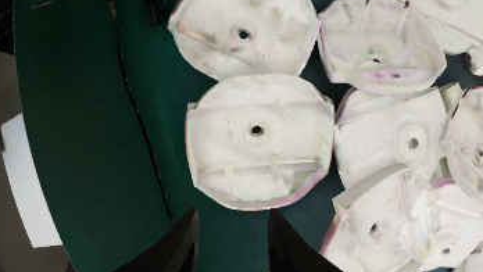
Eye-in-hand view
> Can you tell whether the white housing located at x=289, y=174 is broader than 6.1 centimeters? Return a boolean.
True
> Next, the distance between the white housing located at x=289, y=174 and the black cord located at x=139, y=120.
In the real scene, the white housing located at x=289, y=174 and the black cord located at x=139, y=120 are separated by 13.4 centimeters, point to point.
